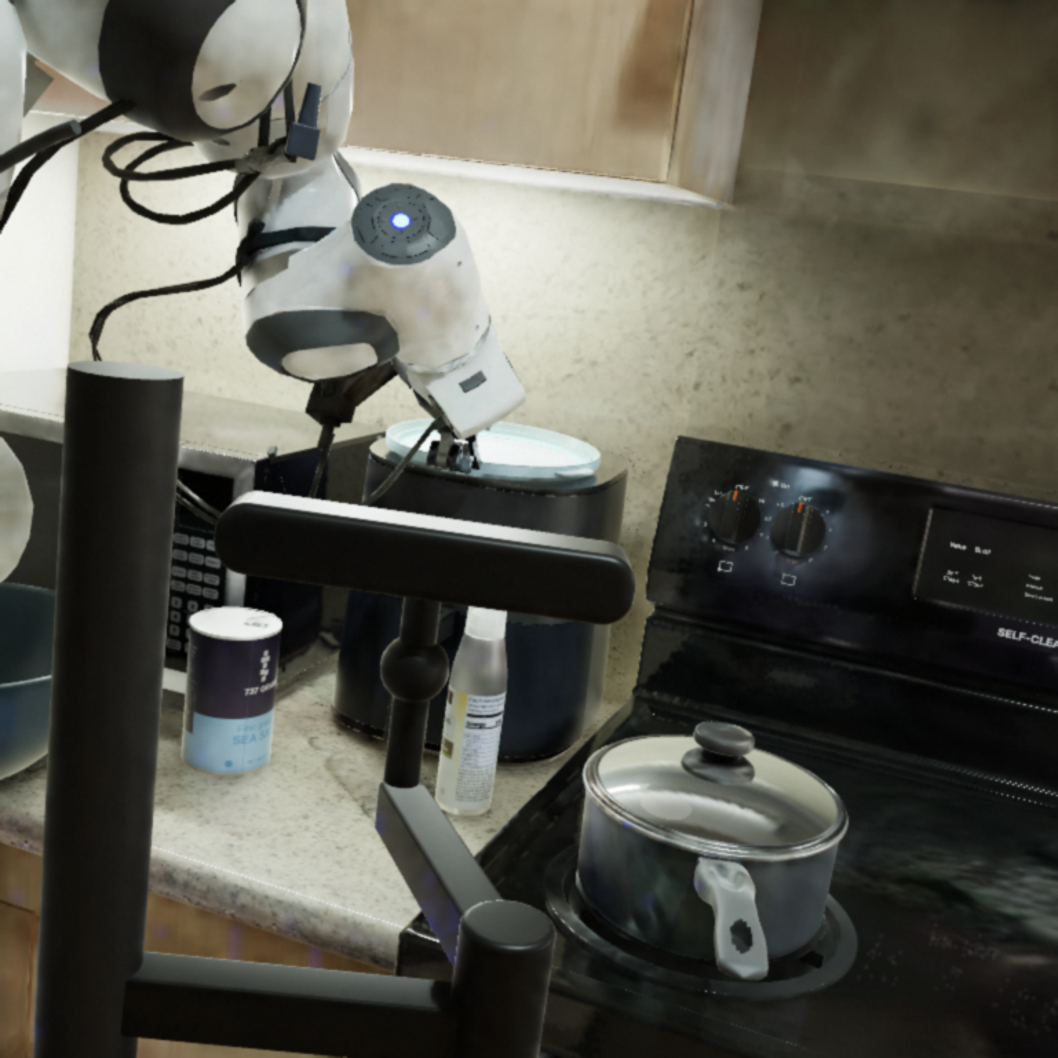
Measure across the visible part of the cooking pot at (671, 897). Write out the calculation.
Physical span ≈ 17.7 cm
Edges: (580, 837), (825, 907)
Span in the image = √((825 − 580)² + (907 − 837)²) = 255 px
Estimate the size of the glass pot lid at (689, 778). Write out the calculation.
Physical span ≈ 18.9 cm
Edges: (593, 755), (847, 818)
Span in the image = √((847 − 593)² + (818 − 755)²) = 262 px
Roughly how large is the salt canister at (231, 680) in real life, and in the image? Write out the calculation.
Physical span ≈ 16.0 cm
Edges: (226, 775), (236, 607)
Span in the image = √((236 − 226)² + (775 − 607)²) = 168 px
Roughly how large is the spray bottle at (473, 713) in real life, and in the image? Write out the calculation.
Physical span ≈ 16.8 cm
Edges: (460, 815), (484, 639)
Span in the image = √((484 − 460)² + (815 − 639)²) = 178 px
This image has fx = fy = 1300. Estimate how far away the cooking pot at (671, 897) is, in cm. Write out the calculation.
Distance = focal length × physical span ÷ span in the image = 1300 × 17.7 ÷ 255 = 90.2 cm
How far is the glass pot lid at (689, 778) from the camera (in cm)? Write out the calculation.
Distance = focal length × physical span ÷ span in the image = 1300 × 18.9 ÷ 262 = 93.8 cm
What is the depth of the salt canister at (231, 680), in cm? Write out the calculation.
Distance = focal length × physical span ÷ span in the image = 1300 × 16.0 ÷ 168 = 123.8 cm
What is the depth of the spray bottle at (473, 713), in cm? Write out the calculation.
Distance = focal length × physical span ÷ span in the image = 1300 × 16.8 ÷ 178 = 122.7 cm
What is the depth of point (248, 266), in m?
0.957
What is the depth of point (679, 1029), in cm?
80.8
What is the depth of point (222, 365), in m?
1.662
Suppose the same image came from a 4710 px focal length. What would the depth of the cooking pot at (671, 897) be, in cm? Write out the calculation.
Distance = focal length × physical span ÷ span in the image = 4710 × 17.7 ÷ 255 = 326.9 cm
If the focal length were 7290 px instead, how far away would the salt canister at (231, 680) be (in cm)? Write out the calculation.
Distance = focal length × physical span ÷ span in the image = 7290 × 16.0 ÷ 168 = 694.3 cm
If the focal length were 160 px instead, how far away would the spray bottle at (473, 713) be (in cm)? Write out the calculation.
Distance = focal length × physical span ÷ span in the image = 160 × 16.8 ÷ 178 = 15.1 cm
